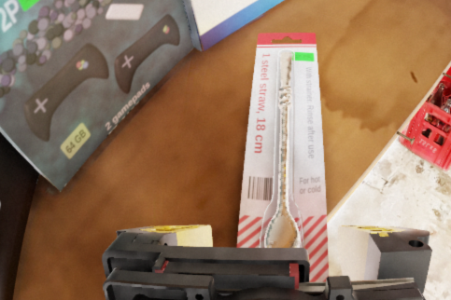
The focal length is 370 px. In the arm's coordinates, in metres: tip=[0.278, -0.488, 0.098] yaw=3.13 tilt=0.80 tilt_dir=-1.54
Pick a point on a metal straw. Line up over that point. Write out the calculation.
Metal straw: pixel (300, 208)
Where the gripper would land: (275, 244)
Gap right in the image ≈ 0.015 m
Gap up in the image ≈ 0.027 m
Image right, in the arm's axes = (cos(yaw), sin(yaw)) = (cos(3.13), sin(3.13)) = (-1.000, 0.012)
Image up, in the arm's axes = (-sin(yaw), cos(yaw)) = (-0.012, -1.000)
Move = gap right × image right + gap up × image up = 0.015 × (-1.000, 0.012) + 0.027 × (-0.012, -1.000) = (-0.015, -0.027) m
New position = tip + move = (0.278, -0.488) + (-0.015, -0.027) = (0.263, -0.515) m
Length of the move = √((-0.015)² + (-0.027)²) = 0.031 m
Lined up to begin with (within 0.02 m)? 0.031 ≥ 0.02, so no
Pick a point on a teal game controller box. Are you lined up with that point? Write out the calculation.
Teal game controller box: pixel (103, 27)
Where the gripper would land: (275, 244)
Gap right in the image ≈ -0.115 m
Gap up in the image ≈ 0.125 m
Image right, in the arm's axes = (cos(yaw), sin(yaw)) = (cos(3.13), sin(3.13)) = (-1.000, 0.012)
Image up, in the arm's axes = (-sin(yaw), cos(yaw)) = (-0.012, -1.000)
Move = gap right × image right + gap up × image up = -0.115 × (-1.000, 0.012) + 0.125 × (-0.012, -1.000) = (0.114, -0.126) m
New position = tip + move = (0.278, -0.488) + (0.114, -0.126) = (0.392, -0.614) m
Length of the move = √(0.114² + (-0.126)²) = 0.170 m
Lined up (within 0.02 m)? 0.170 ≥ 0.02, so no
